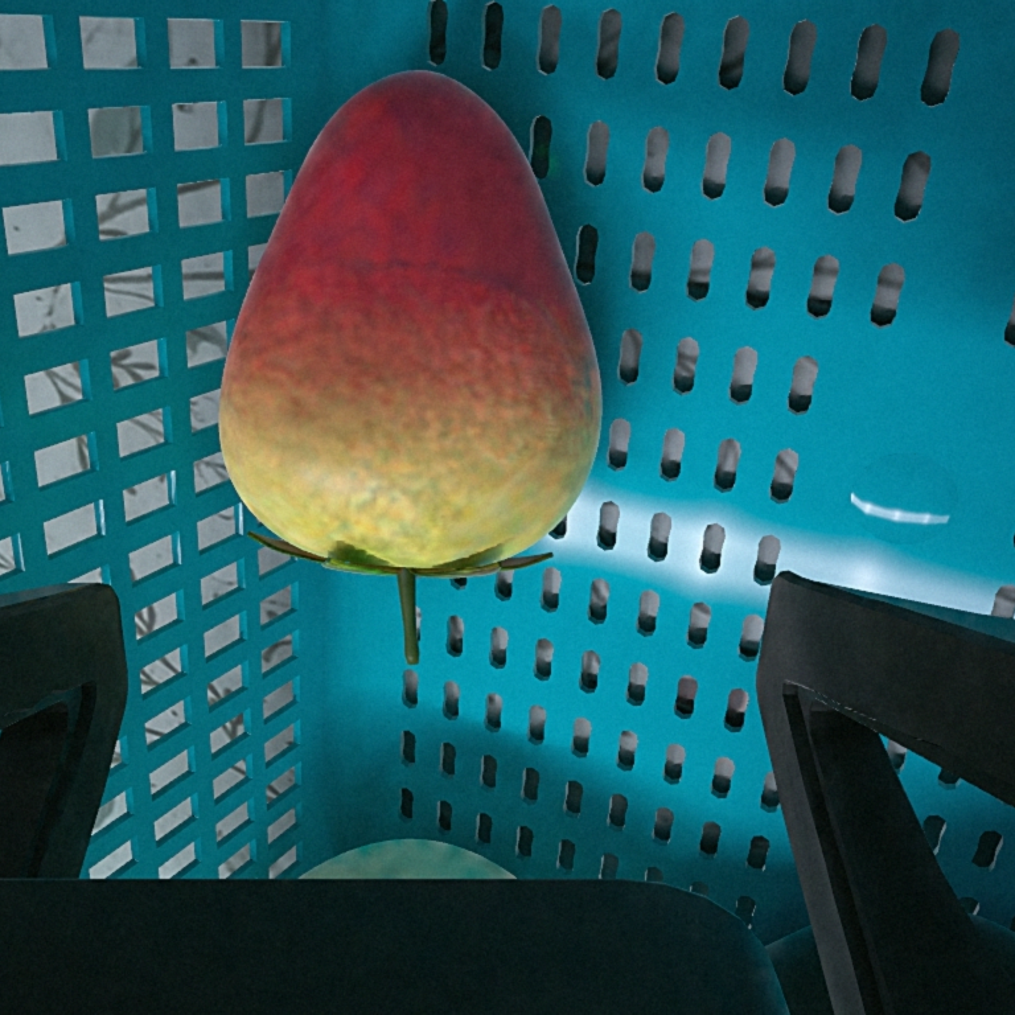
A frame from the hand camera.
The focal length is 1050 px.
**How far away from the viewer does the red yellow fruit @ (414, 234) sit? Roughly is fine.**
5 inches

**Does a 2.9 inches opening suffice to grasp the red yellow fruit @ (414, 234) across its width? Reply YES or NO.**
YES

**Quick check: how far is the red yellow fruit @ (414, 234) from the turquoise plastic basket @ (970, 426)? Roughly is fine.**
3 inches

